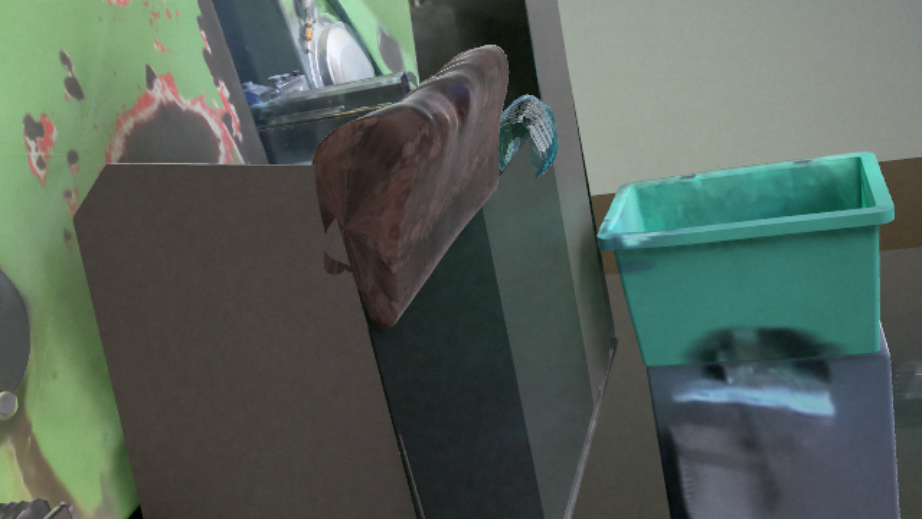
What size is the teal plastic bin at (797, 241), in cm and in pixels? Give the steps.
Actual size ≈ 29.8 cm
Edges: (621, 279), (878, 251)
Size in the image = √((878 - 621)² + (279 - 251)²) = 259 px
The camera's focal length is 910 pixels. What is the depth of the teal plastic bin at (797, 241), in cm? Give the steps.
Distance from the camera = focal length × actual size / size in the image = 910 × 29.8 / 259 = 104.7 cm
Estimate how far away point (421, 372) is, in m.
0.640
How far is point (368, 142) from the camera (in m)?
0.517
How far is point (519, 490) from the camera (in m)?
0.841
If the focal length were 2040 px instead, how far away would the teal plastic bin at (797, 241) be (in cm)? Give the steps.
Distance from the camera = focal length × actual size / size in the image = 2040 × 29.8 / 259 = 234.7 cm
